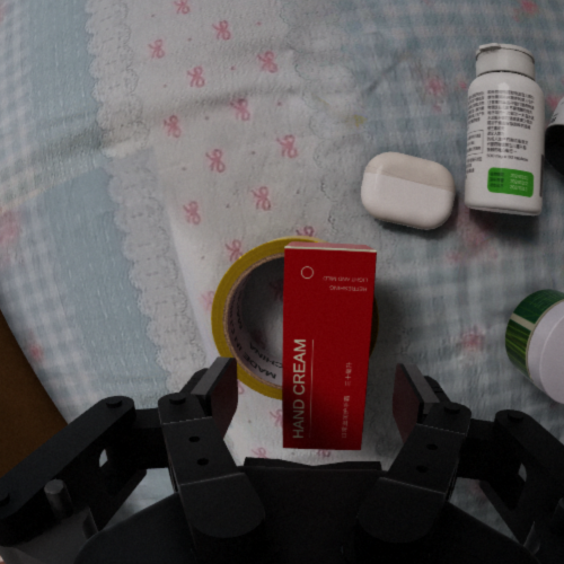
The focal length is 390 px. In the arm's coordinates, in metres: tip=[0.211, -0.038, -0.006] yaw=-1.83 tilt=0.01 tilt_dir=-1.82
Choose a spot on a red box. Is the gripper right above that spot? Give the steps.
Red box: at (309, 362)
Where the gripper would land: (316, 360)
Error right in the picture ~ -0.003 m
Error up in the picture ~ -0.001 m
Picture right, in the arm's axes = (cos(yaw), sin(yaw)) = (cos(-1.83), sin(-1.83)) = (-0.256, -0.967)
Picture up, in the arm's axes = (-sin(yaw), cos(yaw)) = (0.967, -0.256)
Move = error right * picture right + error up * picture up = -0.003 * (-0.256, -0.967) + (-0.001) * (0.967, -0.256) = (0.000, 0.003) m
New position = tip + move = (0.211, -0.038) + (0.000, 0.003) = (0.211, -0.035) m
Distance to move = sqrt(0.000**2 + 0.003**2) = 0.003 m
Lined up (within 0.02 m)? 0.003 < 0.02, so yes
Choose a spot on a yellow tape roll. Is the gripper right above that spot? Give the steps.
Yellow tape roll: at (267, 366)
Where the gripper would land: (316, 360)
Error right in the picture ~ -0.030 m
Error up in the picture ~ -0.027 m
Picture right, in the arm's axes = (cos(yaw), sin(yaw)) = (cos(-1.83), sin(-1.83)) = (-0.256, -0.967)
Picture up, in the arm's axes = (-sin(yaw), cos(yaw)) = (0.967, -0.256)
Move = error right * picture right + error up * picture up = -0.030 * (-0.256, -0.967) + (-0.027) * (0.967, -0.256) = (-0.018, 0.036) m
New position = tip + move = (0.211, -0.038) + (-0.018, 0.036) = (0.193, -0.002) m
Distance to move = sqrt((-0.018)**2 + 0.036**2) = 0.040 m
Lined up (within 0.02 m)? 0.040 >= 0.02, so no
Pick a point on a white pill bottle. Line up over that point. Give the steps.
White pill bottle: at (491, 122)
Where the gripper would land: (316, 360)
Error right in the picture ~ 0.092 m
Error up in the picture ~ 0.126 m
Picture right, in the arm's axes = (cos(yaw), sin(yaw)) = (cos(-1.83), sin(-1.83)) = (-0.256, -0.967)
Picture up, in the arm's axes = (-sin(yaw), cos(yaw)) = (0.967, -0.256)
Move = error right * picture right + error up * picture up = 0.092 * (-0.256, -0.967) + 0.126 * (0.967, -0.256) = (0.098, -0.121) m
New position = tip + move = (0.211, -0.038) + (0.098, -0.121) = (0.309, -0.159) m
Distance to move = sqrt(0.098**2 + (-0.121)**2) = 0.156 m
Lined up before the move (within 0.02 m)? 0.156 >= 0.02, so no
